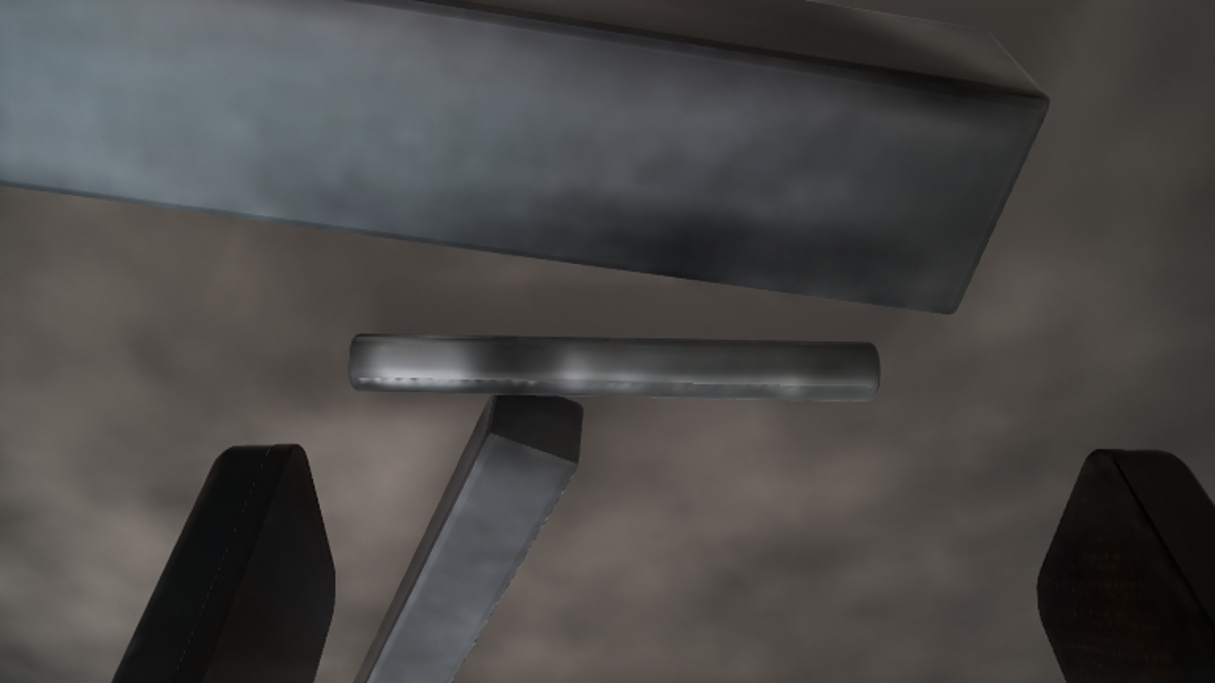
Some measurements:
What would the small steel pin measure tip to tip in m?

~0.055 m

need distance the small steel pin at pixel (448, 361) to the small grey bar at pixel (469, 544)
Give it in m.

~0.024 m

